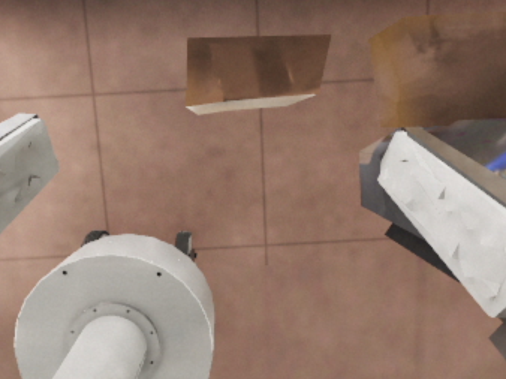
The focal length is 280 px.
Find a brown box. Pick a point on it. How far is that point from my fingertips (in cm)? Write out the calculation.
Where the fingertips would meet: at (220, 150), depth ≈ 7.2 cm
Brown box: at (282, 71), depth ≈ 67.3 cm
Ahead = object depth - fingertip depth = 67.3 - 7.2 = 60.1 cm
Right of the fingertips ≈ 14.0 cm
Down from the fingertips ≈ -21.9 cm
Distance = √(ahead² + right² + down²) = √(60.1² + 14.0² + (-21.9)²) = 65.5 cm
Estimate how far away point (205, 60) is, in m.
0.662
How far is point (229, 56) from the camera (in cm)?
66.1
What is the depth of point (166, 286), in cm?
74.1
